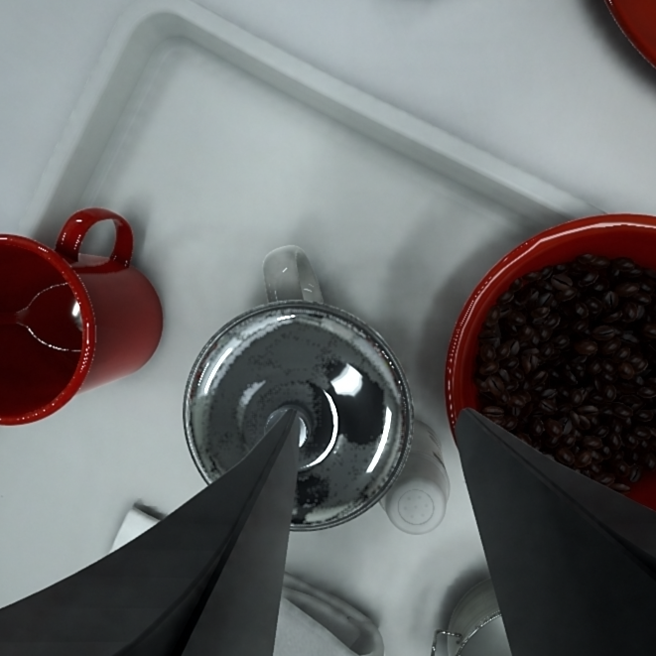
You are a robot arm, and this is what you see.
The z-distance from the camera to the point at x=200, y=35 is 25 centimetres.
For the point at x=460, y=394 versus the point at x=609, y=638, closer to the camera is the point at x=609, y=638.
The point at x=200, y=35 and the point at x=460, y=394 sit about 25 centimetres from each other.
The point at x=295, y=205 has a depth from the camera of 27 centimetres.
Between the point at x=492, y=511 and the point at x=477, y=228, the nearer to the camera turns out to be the point at x=492, y=511.
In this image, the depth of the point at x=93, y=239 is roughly 28 centimetres.
